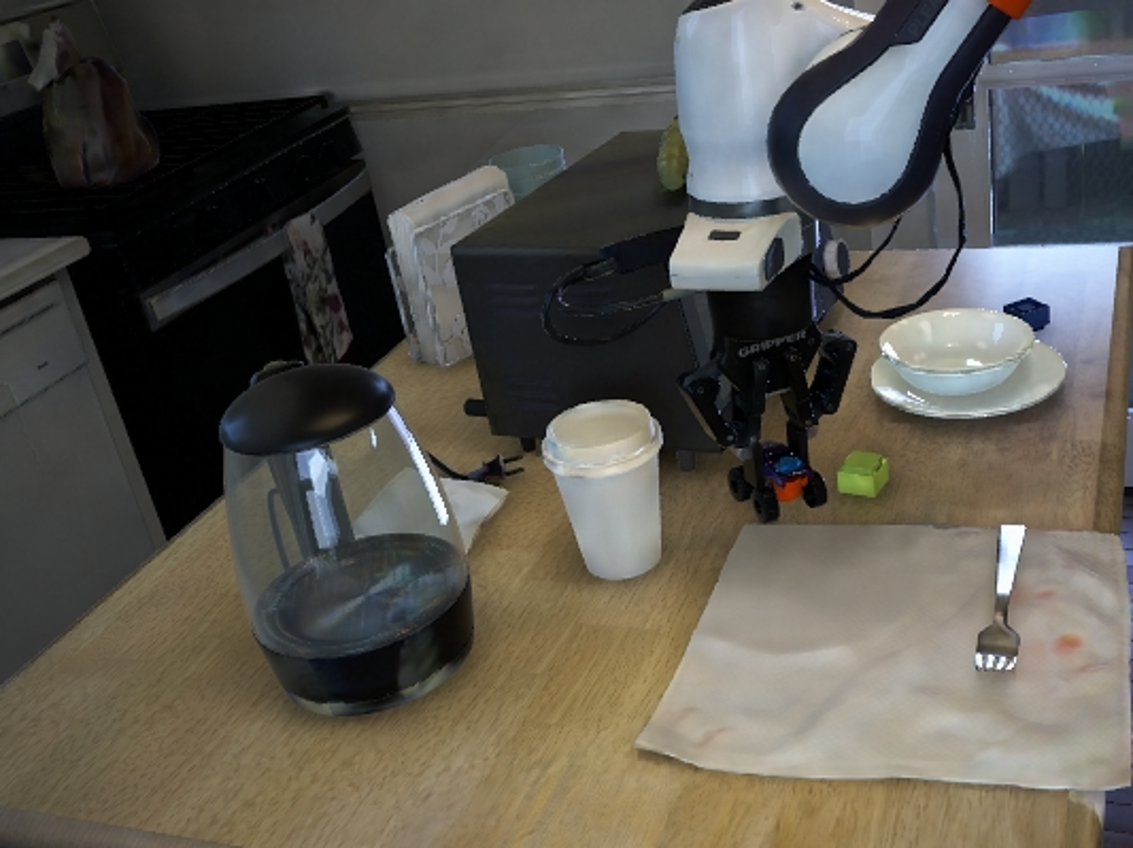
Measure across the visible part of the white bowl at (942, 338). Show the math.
True size ≈ 13.5 cm
Edges: (880, 341), (1033, 341)
Apparent size = 1033 - 880 = 153 px
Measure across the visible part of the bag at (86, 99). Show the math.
True size ≈ 15.6 cm
Edges: (42, 122), (124, 80)
Apparent size = √((124 - 42)² + (122 - 80)²) = 92 px
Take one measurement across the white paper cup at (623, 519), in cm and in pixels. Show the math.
True size ≈ 6.4 cm
Edges: (574, 528), (658, 514)
Apparent size = √((658 - 574)² + (528 - 514)²) = 85 px
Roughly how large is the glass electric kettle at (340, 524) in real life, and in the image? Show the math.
True size ≈ 23.0 cm
Edges: (300, 361), (383, 694)
Apparent size = √((383 - 300)² + (694 - 361)²) = 343 px
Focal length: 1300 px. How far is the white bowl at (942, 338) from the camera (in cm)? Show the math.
Depth = focal length · true size / apparent size = 1300 · 13.5 / 153 = 114.7 cm
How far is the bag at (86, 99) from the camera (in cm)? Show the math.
Depth = focal length · true size / apparent size = 1300 · 15.6 / 92 = 220.4 cm
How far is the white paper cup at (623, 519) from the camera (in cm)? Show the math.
Depth = focal length · true size / apparent size = 1300 · 6.4 / 85 = 97.9 cm
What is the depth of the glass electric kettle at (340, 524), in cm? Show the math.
Depth = focal length · true size / apparent size = 1300 · 23.0 / 343 = 87.2 cm
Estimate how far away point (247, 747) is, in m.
0.877
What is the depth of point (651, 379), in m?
1.095
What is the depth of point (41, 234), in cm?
219.3
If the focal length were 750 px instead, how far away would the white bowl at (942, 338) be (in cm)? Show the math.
Depth = focal length · true size / apparent size = 750 · 13.5 / 153 = 66.2 cm
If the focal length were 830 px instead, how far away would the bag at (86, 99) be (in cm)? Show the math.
Depth = focal length · true size / apparent size = 830 · 15.6 / 92 = 140.7 cm
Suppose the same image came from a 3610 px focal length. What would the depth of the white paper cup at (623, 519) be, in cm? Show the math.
Depth = focal length · true size / apparent size = 3610 · 6.4 / 85 = 271.8 cm
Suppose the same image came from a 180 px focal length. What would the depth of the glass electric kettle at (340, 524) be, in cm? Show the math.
Depth = focal length · true size / apparent size = 180 · 23.0 / 343 = 12.1 cm
